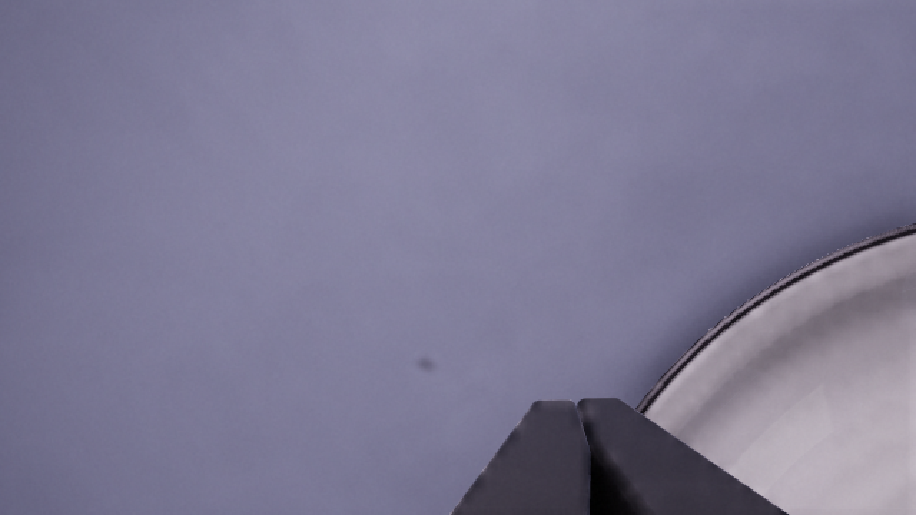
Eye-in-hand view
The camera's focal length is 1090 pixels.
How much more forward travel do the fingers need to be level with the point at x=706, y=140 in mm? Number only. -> 130
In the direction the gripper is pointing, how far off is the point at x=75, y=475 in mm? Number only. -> 116
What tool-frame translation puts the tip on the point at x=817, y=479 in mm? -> right: 55 / down: 53 / forward: 80
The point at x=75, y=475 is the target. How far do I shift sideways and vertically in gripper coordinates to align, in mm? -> left: 98 / down: 75
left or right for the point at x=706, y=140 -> right
